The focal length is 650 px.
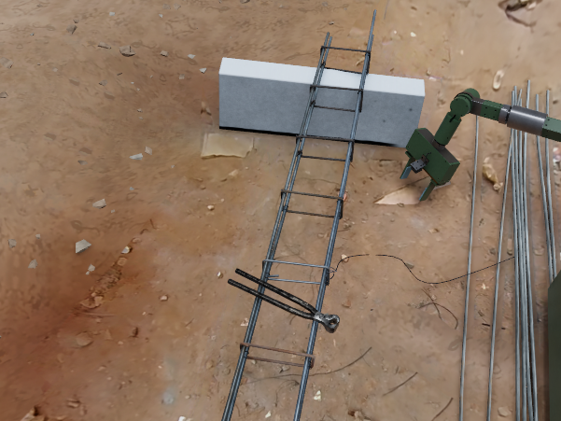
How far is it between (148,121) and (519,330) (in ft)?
4.010

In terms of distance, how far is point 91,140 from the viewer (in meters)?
1.944

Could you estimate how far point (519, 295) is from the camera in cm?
166.4

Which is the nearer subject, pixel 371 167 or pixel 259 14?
pixel 371 167

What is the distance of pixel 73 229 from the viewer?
1.750 meters

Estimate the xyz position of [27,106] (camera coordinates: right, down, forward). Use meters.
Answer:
(-0.750, -0.312, 2.017)

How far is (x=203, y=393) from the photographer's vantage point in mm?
1489

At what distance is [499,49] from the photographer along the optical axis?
7.569 ft

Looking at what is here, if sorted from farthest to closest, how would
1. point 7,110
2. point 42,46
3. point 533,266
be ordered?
point 42,46
point 7,110
point 533,266

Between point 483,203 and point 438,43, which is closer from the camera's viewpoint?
point 483,203

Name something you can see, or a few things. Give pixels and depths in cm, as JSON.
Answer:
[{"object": "grey rebar cage", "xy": [248, 333], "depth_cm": 129.8}]

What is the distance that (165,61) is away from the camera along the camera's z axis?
217.5 cm

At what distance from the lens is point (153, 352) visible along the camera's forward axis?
1.545 m

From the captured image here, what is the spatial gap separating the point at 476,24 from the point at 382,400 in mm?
1560

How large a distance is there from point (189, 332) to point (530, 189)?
1082 millimetres

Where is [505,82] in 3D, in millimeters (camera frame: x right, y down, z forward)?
(793, -451, 2194)

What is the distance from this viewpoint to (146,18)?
231.1 cm

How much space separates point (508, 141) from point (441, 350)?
800 mm
